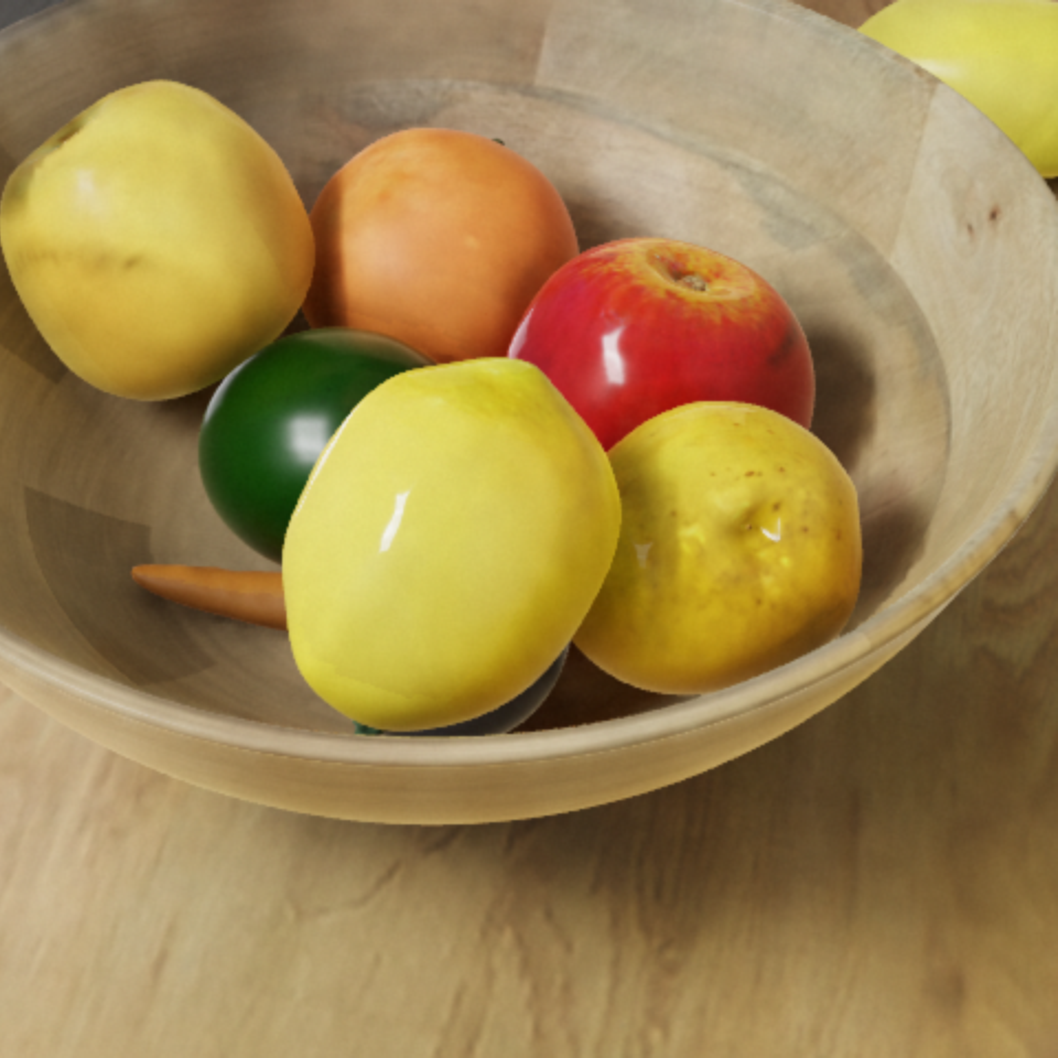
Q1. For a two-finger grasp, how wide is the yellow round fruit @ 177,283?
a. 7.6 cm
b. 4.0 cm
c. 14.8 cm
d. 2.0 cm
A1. a

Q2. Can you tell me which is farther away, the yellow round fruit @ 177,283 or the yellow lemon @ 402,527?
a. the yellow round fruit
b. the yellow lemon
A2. a

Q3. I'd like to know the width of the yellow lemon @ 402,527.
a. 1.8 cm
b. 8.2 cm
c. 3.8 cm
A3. b

